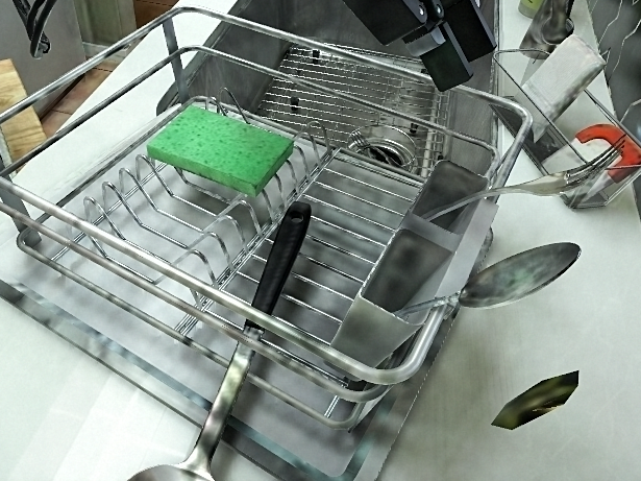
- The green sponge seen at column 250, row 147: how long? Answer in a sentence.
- Along its longest axis, the green sponge seen at column 250, row 147 measures 0.121m.
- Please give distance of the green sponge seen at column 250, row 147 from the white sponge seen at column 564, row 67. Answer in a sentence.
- Measured in 3D, the distance from the green sponge seen at column 250, row 147 to the white sponge seen at column 564, row 67 is 0.379m.
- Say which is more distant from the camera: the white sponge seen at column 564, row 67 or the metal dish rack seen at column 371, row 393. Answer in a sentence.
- Given the white sponge seen at column 564, row 67 and the metal dish rack seen at column 371, row 393, the farther one from the lens is the white sponge.
